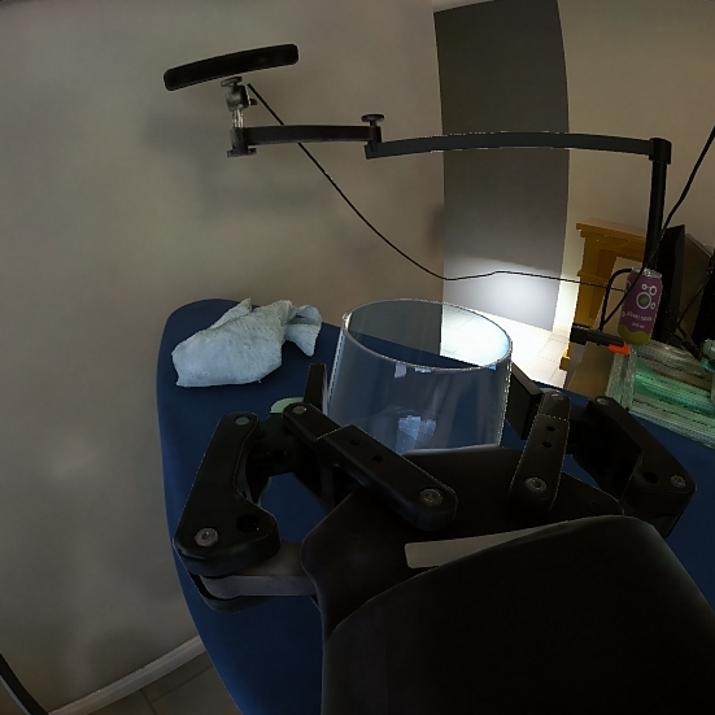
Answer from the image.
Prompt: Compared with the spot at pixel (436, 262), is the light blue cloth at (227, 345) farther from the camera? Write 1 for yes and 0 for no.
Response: 0

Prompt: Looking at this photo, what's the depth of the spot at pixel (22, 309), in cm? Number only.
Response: 32.7

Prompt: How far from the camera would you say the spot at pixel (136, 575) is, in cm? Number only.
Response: 55.2

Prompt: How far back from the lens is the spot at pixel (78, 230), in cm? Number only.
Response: 35.6

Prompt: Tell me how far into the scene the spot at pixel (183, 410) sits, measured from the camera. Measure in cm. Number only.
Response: 26.9

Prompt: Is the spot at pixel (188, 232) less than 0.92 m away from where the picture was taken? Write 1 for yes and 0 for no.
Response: 1

